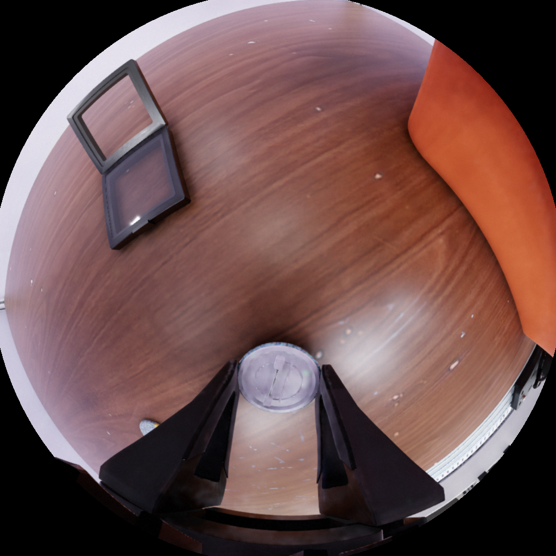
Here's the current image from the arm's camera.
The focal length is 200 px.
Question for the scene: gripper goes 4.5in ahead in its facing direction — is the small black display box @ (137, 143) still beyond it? no
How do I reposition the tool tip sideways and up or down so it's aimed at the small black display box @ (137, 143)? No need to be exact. 4in left; 5in up
